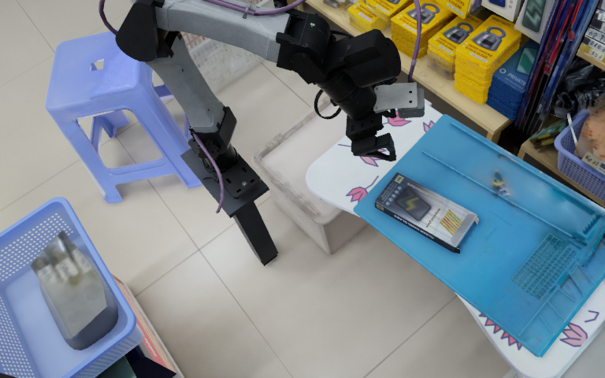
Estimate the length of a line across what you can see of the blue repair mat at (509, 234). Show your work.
Actual size ≈ 42.7 cm
Edge pixels: (406, 152), (588, 297)
Size in pixels = √((588 − 406)² + (297 − 152)²) = 233 px
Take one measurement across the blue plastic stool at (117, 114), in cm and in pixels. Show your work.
Actual size ≈ 47.4 cm
Edge pixels: (70, 39), (157, 177)
Size in pixels = √((157 − 70)² + (177 − 39)²) = 163 px
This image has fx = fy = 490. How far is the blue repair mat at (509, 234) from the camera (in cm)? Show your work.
Depth = focal length × actual size ÷ size in pixels = 490 × 42.7 ÷ 233 = 89.8 cm
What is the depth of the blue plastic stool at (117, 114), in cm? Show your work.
Depth = focal length × actual size ÷ size in pixels = 490 × 47.4 ÷ 163 = 142.5 cm
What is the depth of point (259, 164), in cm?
136.7
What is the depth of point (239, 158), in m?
1.062
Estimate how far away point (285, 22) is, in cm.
69.5
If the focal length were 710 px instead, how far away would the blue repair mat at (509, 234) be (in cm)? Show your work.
Depth = focal length × actual size ÷ size in pixels = 710 × 42.7 ÷ 233 = 130.1 cm
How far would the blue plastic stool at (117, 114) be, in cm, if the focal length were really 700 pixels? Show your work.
Depth = focal length × actual size ÷ size in pixels = 700 × 47.4 ÷ 163 = 203.6 cm
